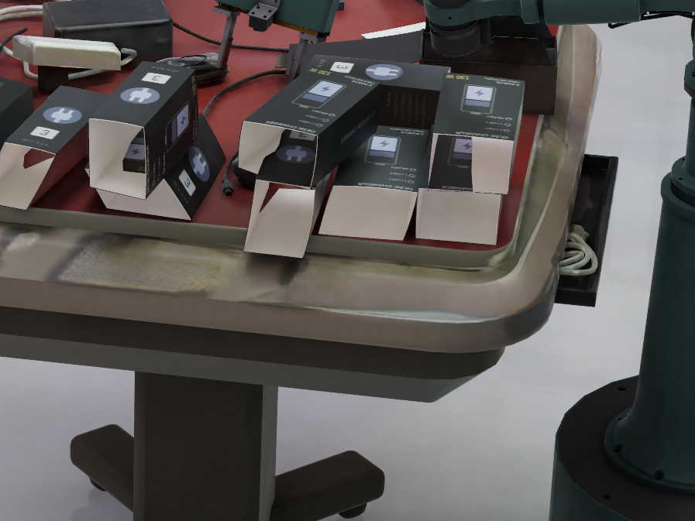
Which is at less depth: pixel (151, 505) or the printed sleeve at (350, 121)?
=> printed sleeve at (350, 121)
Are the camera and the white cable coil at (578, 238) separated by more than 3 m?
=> yes
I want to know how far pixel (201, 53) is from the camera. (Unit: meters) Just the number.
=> 4.74
